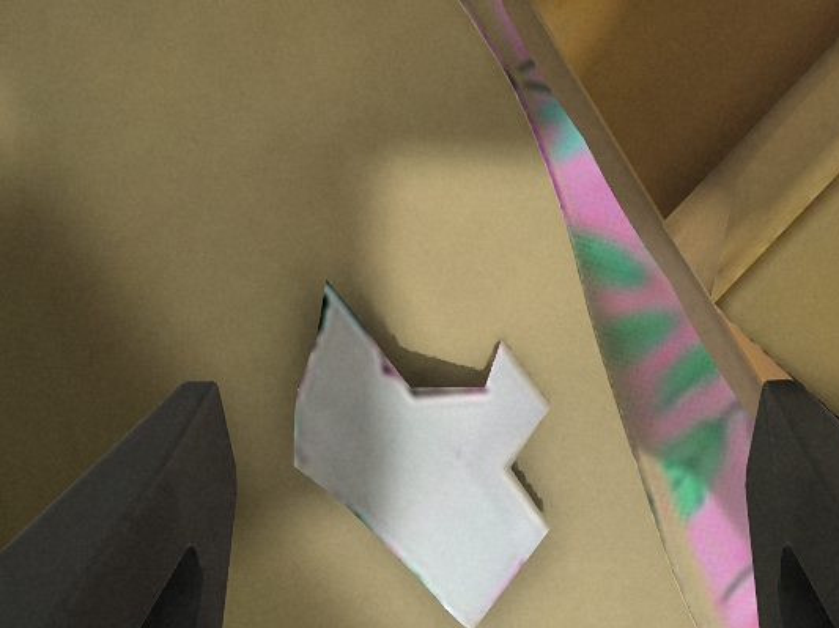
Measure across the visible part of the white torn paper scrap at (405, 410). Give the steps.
Real size ≈ 6.5 cm
Edges: (318, 328), (542, 539)
Size in pixels = √((542 − 318)² + (539 − 328)²) = 308 px
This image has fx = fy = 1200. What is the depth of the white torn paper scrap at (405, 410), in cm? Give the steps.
Depth = focal length × real size / size in pixels = 1200 × 6.5 / 308 = 25.3 cm
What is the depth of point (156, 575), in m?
0.090
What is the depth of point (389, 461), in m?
0.239
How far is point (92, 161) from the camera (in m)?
0.251
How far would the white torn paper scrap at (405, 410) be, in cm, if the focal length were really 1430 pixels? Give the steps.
Depth = focal length × real size / size in pixels = 1430 × 6.5 / 308 = 30.2 cm
